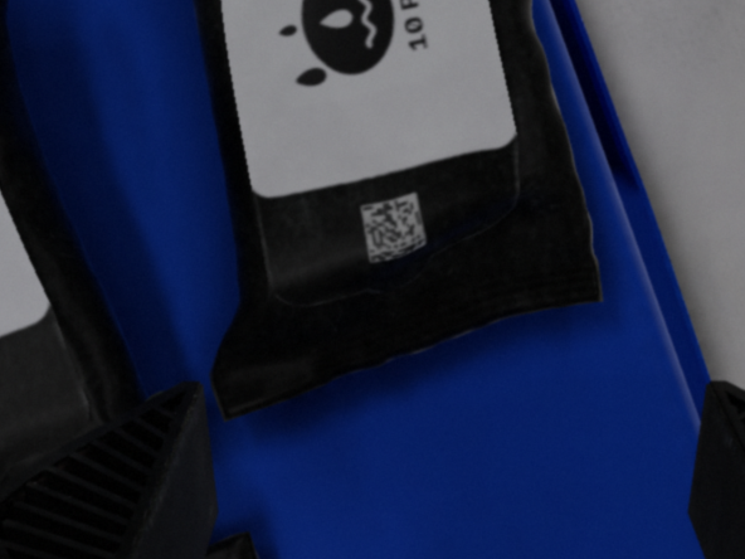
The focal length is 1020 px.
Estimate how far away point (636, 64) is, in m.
0.317
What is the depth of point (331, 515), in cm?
22.8
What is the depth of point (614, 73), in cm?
31.7
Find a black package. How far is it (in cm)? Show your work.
Position in the image: (428, 68)
Edges: (224, 180), (573, 159)
Size in pixels = sqrt((573 - 224)^2 + (180 - 159)^2) = 350 px
True size: about 7.2 cm
Distance from the camera = focal length * true size / size in pixels = 1020 * 7.2 / 350 = 21.0 cm
